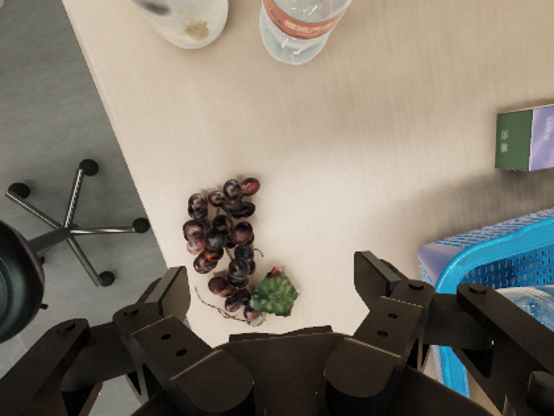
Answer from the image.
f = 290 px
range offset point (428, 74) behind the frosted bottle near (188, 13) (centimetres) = 8.5
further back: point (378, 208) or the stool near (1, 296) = stool near (1, 296)
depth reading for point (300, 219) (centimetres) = 30.4
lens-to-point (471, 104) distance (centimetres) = 29.1
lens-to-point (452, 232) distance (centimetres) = 31.9
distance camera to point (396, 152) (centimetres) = 29.6
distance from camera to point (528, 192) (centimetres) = 31.5
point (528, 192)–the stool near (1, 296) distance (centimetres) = 91.3
